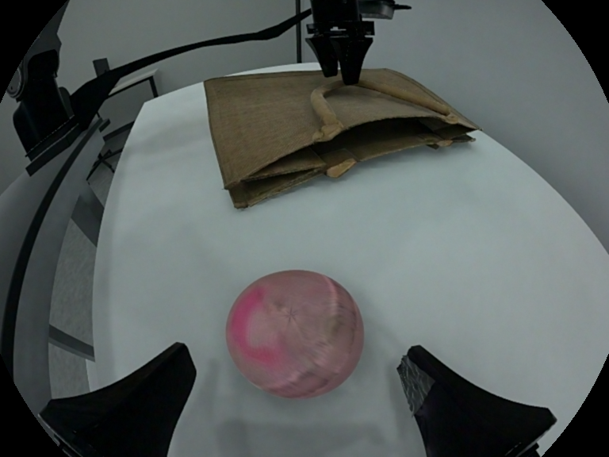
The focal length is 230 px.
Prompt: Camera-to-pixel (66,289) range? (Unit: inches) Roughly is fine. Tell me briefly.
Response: Pixel (66,289) has a depth from the camera of 33 inches.

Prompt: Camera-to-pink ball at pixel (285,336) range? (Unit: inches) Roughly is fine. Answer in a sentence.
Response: The pink ball at pixel (285,336) has a depth from the camera of 3 inches.

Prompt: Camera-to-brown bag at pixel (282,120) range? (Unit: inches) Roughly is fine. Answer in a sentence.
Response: The brown bag at pixel (282,120) has a depth from the camera of 9 inches.

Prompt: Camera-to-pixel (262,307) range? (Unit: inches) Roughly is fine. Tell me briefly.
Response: Pixel (262,307) has a depth from the camera of 4 inches.

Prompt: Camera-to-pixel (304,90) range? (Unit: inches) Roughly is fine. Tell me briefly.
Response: Pixel (304,90) has a depth from the camera of 12 inches.

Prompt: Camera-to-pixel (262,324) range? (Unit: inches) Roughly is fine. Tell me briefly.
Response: Pixel (262,324) has a depth from the camera of 3 inches.

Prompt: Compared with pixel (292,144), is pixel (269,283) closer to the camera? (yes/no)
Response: yes

